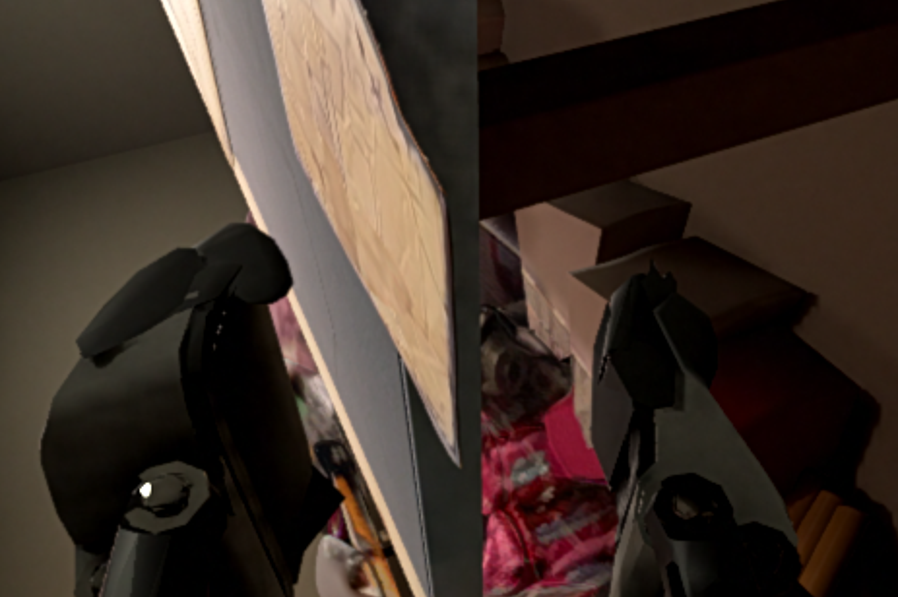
lateral correction for point (x=396, y=229):
left
point (x=817, y=26) horizontal side vs hand:
right
gripper advance to level with point (x=396, y=229):
0.031 m
left/right shift for point (x=381, y=425):
left by 0.026 m
fingers to point (x=817, y=26) forward along the approach axis:
0.359 m
